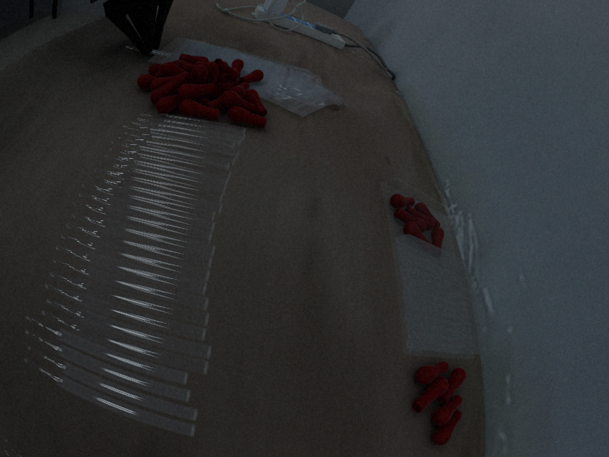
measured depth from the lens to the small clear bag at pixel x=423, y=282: 20.5 cm
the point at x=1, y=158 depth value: 10.9 cm
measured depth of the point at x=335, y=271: 19.6 cm
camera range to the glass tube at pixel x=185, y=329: 12.2 cm
